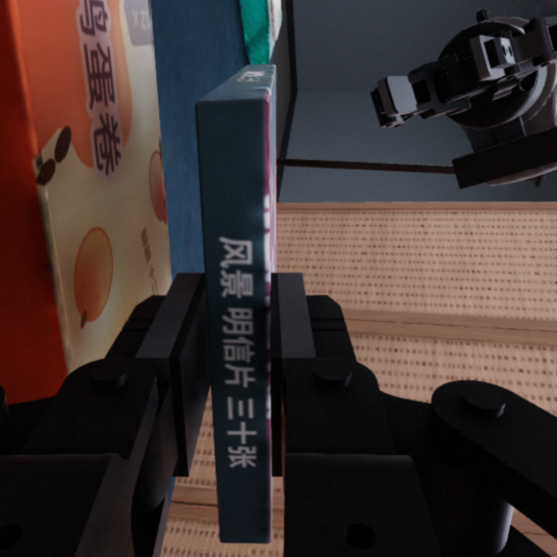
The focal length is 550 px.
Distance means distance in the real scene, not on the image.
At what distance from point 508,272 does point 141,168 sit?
1.417m

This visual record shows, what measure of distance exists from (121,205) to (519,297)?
4.503 ft

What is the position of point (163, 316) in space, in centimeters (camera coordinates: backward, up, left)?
(-9.2, -0.6, 1.9)

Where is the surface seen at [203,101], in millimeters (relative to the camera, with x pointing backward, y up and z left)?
(-88, 28, 12)

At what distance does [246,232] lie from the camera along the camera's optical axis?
96 mm

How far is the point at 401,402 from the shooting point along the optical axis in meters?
0.077

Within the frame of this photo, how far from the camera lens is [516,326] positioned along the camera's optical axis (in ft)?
4.276

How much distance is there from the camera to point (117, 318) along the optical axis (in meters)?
0.183

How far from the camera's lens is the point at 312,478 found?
49 millimetres

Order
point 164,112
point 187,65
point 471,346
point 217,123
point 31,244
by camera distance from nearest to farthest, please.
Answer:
point 217,123
point 31,244
point 164,112
point 187,65
point 471,346

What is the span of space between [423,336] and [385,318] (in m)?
0.101

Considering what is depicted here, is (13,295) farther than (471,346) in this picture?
No

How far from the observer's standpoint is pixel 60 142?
14.1 cm

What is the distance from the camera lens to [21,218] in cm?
13.7

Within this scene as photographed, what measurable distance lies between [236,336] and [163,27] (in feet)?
1.492

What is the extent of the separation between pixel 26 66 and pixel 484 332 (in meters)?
1.304

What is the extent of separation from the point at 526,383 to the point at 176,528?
2.593 ft

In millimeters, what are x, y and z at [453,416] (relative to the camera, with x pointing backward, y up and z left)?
(-66, -17, -21)

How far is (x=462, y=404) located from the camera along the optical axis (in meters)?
0.068

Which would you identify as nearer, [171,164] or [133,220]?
[133,220]

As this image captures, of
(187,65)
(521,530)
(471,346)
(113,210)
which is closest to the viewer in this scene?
(113,210)

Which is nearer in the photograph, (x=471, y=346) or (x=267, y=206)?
(x=267, y=206)

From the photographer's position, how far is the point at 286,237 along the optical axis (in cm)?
165.1
